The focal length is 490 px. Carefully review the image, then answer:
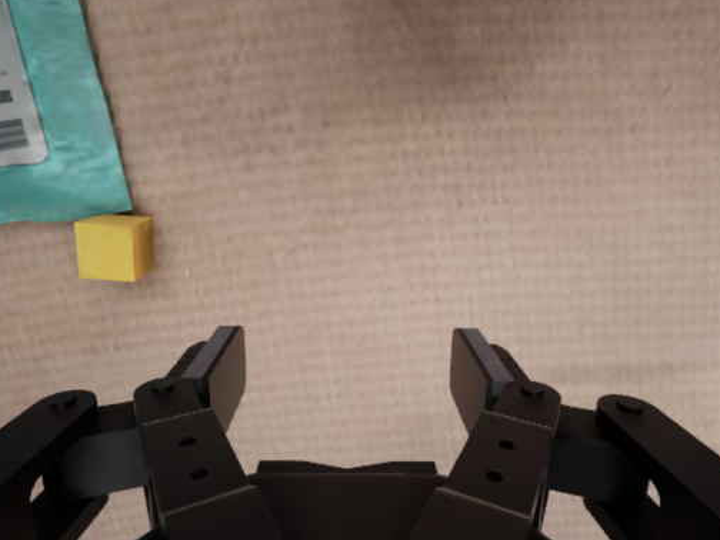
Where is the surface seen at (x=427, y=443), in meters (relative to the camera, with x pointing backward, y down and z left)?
(-0.379, 0.133, -0.052)

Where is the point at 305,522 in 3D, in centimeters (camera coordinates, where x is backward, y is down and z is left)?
(-7.2, 3.7, 0.8)

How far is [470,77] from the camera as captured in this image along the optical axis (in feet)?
1.018

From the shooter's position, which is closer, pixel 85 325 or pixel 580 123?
pixel 580 123

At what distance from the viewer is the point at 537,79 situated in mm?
311

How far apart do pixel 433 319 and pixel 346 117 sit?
15.1cm

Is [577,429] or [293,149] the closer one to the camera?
[577,429]

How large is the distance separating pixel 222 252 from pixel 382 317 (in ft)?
0.396

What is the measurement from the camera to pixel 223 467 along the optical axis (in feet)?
0.242

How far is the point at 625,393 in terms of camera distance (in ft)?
1.219

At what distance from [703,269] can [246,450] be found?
35.7 cm

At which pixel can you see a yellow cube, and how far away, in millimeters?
(133,247), 298 millimeters

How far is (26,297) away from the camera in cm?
34.0

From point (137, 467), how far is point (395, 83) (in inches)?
10.63

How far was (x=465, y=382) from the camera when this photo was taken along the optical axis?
0.136 metres

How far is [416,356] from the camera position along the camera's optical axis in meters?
0.359

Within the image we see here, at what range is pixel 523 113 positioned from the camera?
1.039 ft

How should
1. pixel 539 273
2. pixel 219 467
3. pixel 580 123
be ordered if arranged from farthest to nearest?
pixel 539 273 > pixel 580 123 > pixel 219 467
